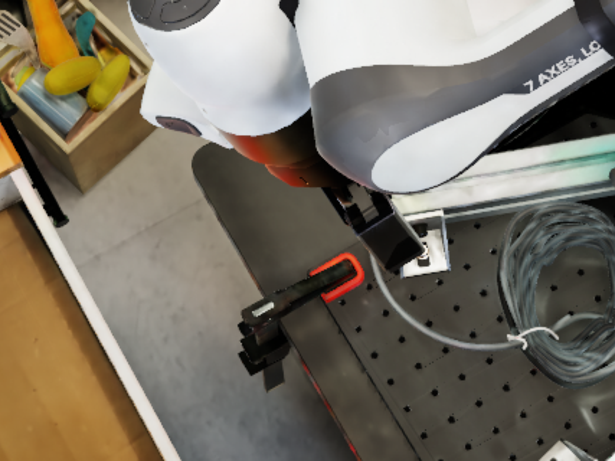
what's the real distance the point at 388,35 to the point at 461,285
Use cm.

67 centimetres

Relative to the camera, is the point at 461,285 nearer than the point at 388,35?

Nope

Could you check which is nearer to the camera, the point at 211,247 or the point at 586,435?

The point at 586,435

So how far is the point at 211,247 from the point at 120,408, in cm?

56 centimetres

What's the depth to the point at 120,408, in cm?

215 centimetres

